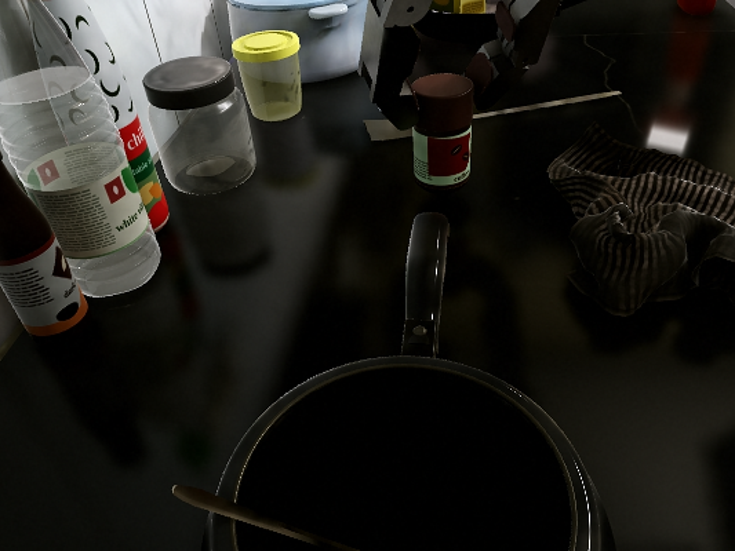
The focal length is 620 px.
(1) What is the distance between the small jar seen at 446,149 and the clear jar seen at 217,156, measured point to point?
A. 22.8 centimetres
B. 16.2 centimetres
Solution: A. 22.8 centimetres
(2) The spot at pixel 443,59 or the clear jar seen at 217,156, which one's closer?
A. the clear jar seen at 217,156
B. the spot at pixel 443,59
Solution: A. the clear jar seen at 217,156
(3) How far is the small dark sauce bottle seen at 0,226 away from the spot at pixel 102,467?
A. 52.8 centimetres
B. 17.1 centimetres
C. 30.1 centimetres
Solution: B. 17.1 centimetres
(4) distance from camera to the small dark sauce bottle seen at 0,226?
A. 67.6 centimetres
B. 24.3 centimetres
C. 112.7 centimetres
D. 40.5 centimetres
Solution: D. 40.5 centimetres
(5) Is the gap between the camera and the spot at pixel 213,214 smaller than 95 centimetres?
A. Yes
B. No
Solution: A. Yes
